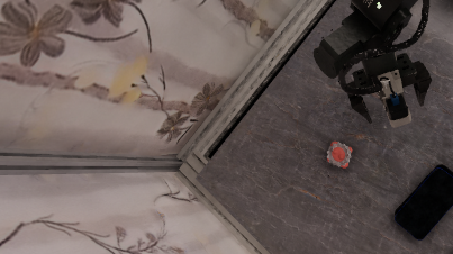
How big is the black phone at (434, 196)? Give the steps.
Real size ~ 14.6 cm
Edge pixels: (406, 230), (452, 176)
Size in pixels = sqrt((452 - 406)**2 + (230 - 176)**2) = 71 px
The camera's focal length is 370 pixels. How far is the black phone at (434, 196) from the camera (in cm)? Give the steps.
Distance = focal length * real size / size in pixels = 370 * 14.6 / 71 = 76.1 cm
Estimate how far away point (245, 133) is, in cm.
92.0
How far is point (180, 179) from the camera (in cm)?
96.8
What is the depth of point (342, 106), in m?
0.861
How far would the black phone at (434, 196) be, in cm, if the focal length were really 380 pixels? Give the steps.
Distance = focal length * real size / size in pixels = 380 * 14.6 / 71 = 78.1 cm
